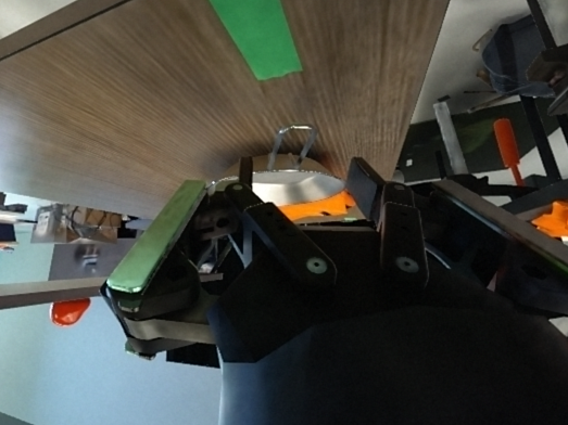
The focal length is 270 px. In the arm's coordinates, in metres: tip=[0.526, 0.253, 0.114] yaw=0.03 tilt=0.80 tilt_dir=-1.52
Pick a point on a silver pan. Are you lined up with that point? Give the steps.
Silver pan: at (302, 184)
Where the gripper would land, going straight down: (295, 121)
Offset right in the image ≈ 0.030 m
Offset up in the image ≈ -0.133 m
Image right, in the arm's axes = (cos(yaw), sin(yaw)) = (cos(0.03), sin(0.03)) = (1.000, 0.030)
Image up, in the arm's axes = (-sin(yaw), cos(yaw)) = (-0.030, 1.000)
Move = offset right · image right + offset up · image up = 0.030 · (1.000, 0.030) + (-0.133) · (-0.030, 1.000) = (0.034, -0.132) m
New position = tip + move = (0.526, 0.253) + (0.034, -0.132) = (0.560, 0.121) m
Length of the move = √(0.034² + (-0.132)²) = 0.136 m
Lined up (within 0.02 m)? 0.136 ≥ 0.02, so no
